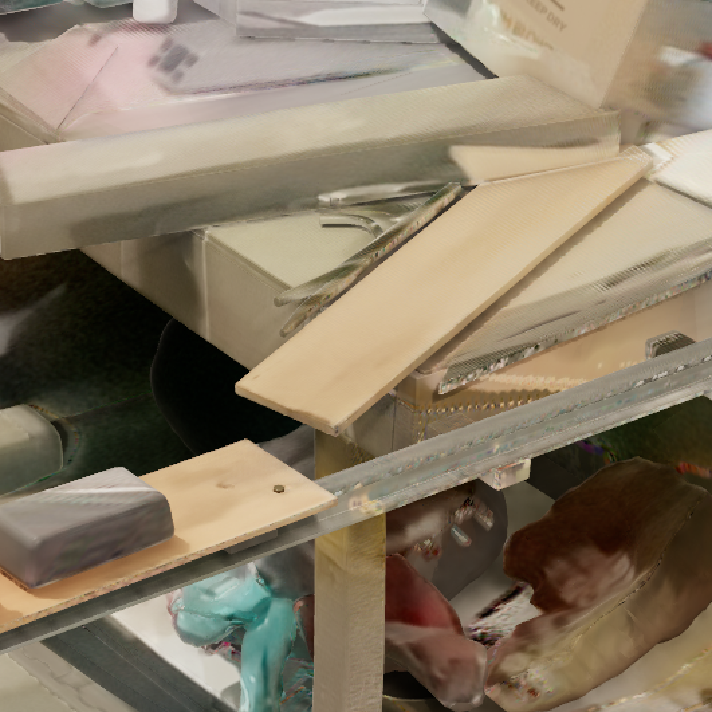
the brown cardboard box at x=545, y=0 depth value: 13.0 ft
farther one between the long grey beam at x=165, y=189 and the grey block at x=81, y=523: the long grey beam
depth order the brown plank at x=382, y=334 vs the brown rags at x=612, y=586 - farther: the brown rags
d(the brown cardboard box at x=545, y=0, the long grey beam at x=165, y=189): 1.6 ft
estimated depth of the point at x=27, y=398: 15.3 ft
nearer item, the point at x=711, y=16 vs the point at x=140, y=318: the point at x=711, y=16
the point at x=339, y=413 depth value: 11.3 ft
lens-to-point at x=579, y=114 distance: 12.7 ft
